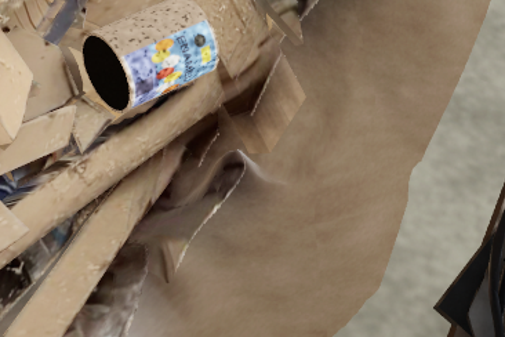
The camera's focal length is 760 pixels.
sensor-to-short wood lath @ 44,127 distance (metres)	0.836
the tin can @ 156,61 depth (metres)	0.865
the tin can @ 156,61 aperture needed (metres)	0.102
